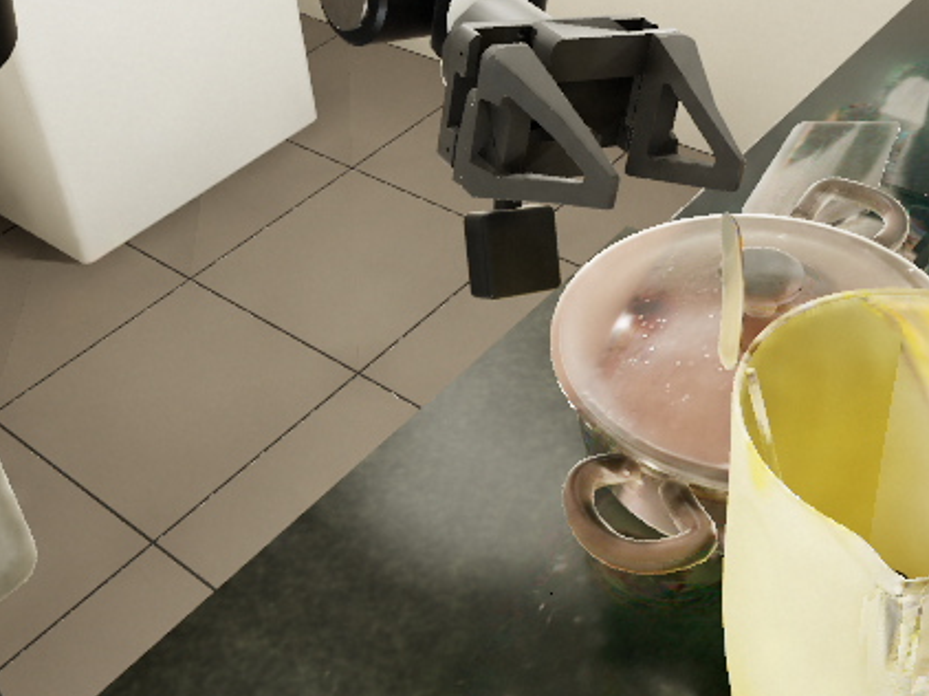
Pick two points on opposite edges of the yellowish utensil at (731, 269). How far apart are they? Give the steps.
Real size: about 5.8 cm
Edge pixels: (730, 369), (732, 215)
Size in pixels = sqrt((732 - 730)^2 + (369 - 215)^2) = 154 px
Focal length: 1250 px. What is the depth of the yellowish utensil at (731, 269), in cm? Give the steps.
Depth = focal length * real size / size in pixels = 1250 * 5.8 / 154 = 47.1 cm
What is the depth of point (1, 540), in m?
0.77
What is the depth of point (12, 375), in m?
2.22
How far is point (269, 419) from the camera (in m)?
2.07
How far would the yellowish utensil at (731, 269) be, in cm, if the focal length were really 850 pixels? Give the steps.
Depth = focal length * real size / size in pixels = 850 * 5.8 / 154 = 32.0 cm
